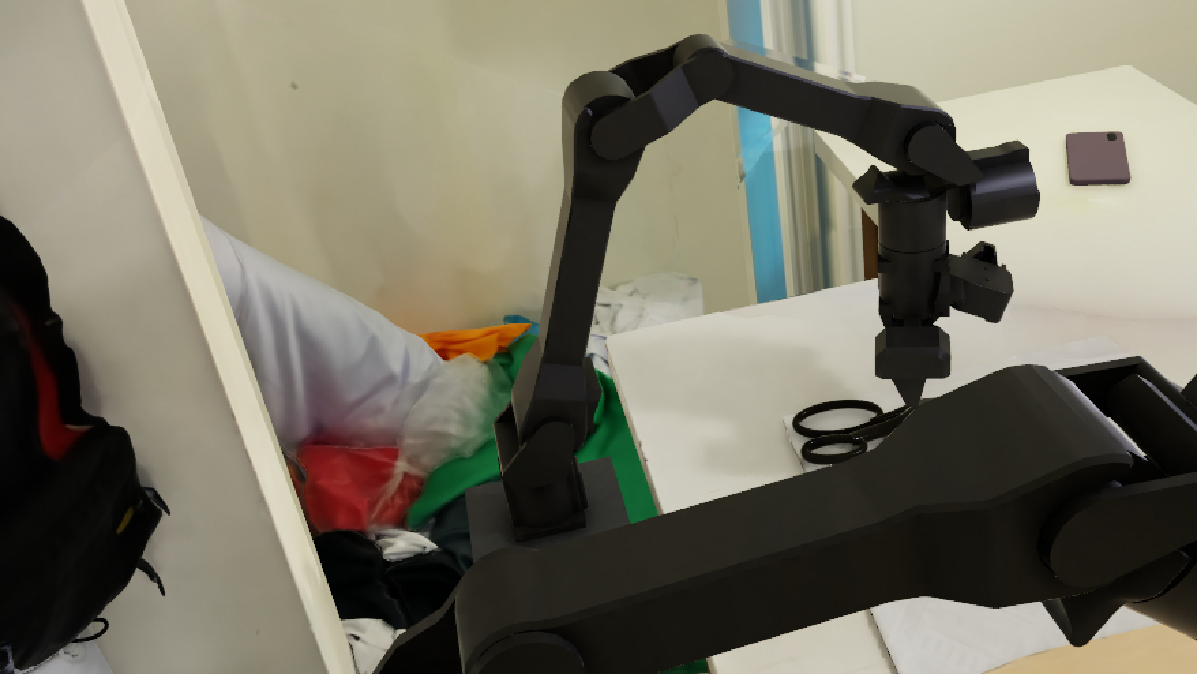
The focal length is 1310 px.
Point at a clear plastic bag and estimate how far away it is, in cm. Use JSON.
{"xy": [464, 412], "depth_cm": 244.7}
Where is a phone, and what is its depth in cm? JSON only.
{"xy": [1094, 160], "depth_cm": 163.7}
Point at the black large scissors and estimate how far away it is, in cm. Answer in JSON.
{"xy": [856, 437], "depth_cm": 118.6}
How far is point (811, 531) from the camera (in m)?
0.418
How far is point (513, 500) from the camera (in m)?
1.136
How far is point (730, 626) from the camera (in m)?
0.421
